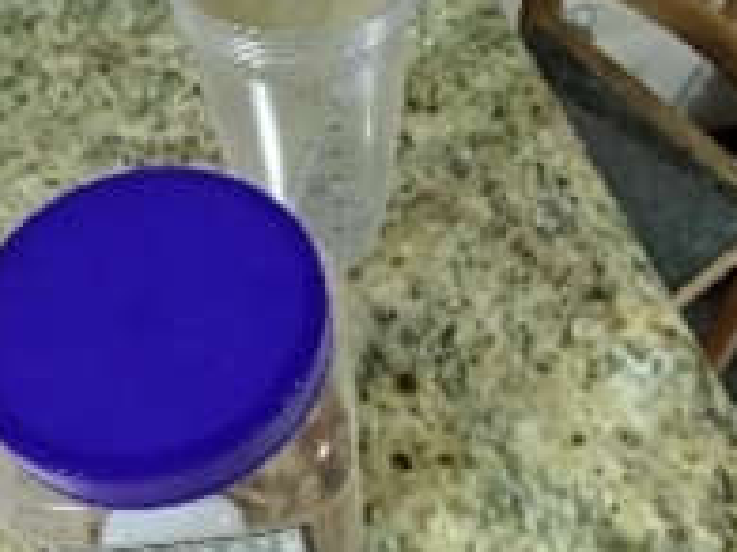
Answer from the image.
Point x=451, y=327 sits 45.8 centimetres from the camera.
The depth of point x=141, y=58 minus the depth of point x=410, y=266 comes out to 9.5 centimetres.
Straight-line distance, point x=88, y=432 to point x=17, y=153: 34.2 centimetres.
The straight-line distance between point x=451, y=327 and point x=515, y=500 is 9.7 centimetres.
Relative to the camera, point x=17, y=153 sits at a depth of 52.9 centimetres.
